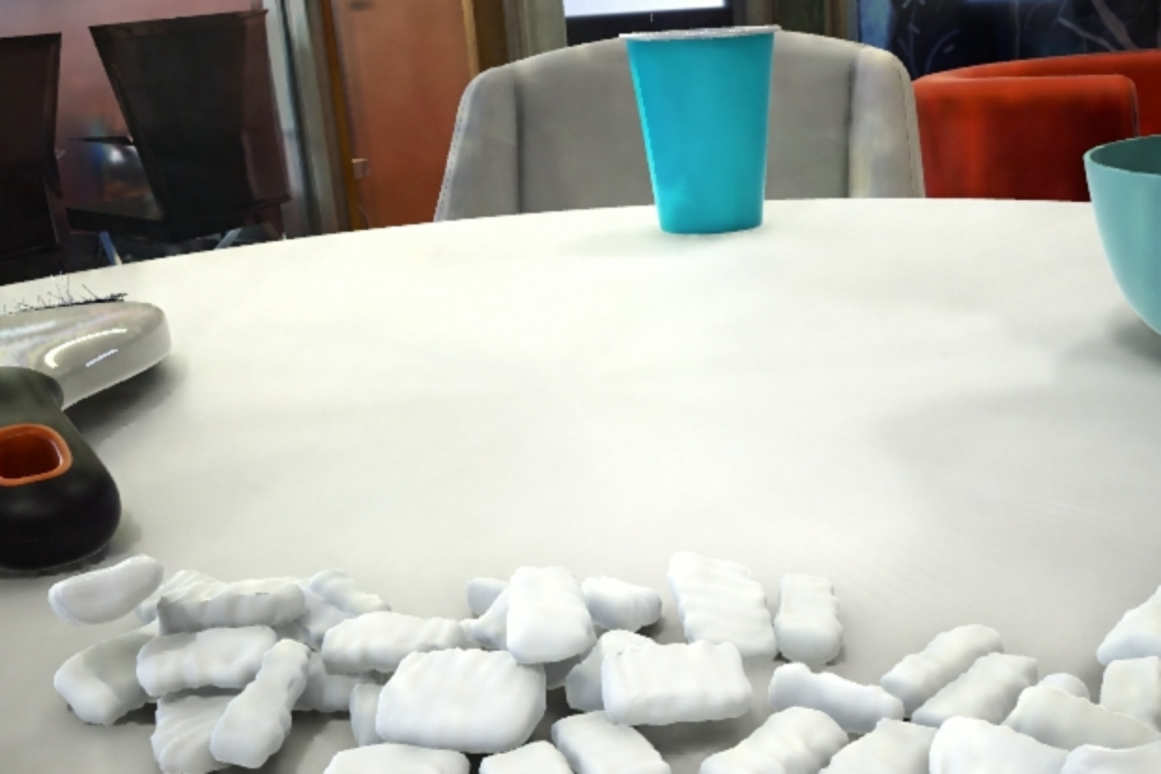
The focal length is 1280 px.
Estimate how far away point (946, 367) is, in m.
0.46
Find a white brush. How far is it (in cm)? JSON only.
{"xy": [53, 500], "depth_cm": 32.1}
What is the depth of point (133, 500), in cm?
37.5
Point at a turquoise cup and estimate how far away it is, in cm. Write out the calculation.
Position in the image: (728, 88)
Edge pixels: (699, 30), (712, 233)
Apparent span = √((712 - 699)² + (233 - 30)²) = 203 px
Actual span ≈ 11.8 cm
Distance from the camera = focal length · actual span / apparent span = 1280 · 11.8 / 203 = 74.4 cm
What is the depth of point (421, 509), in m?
0.35
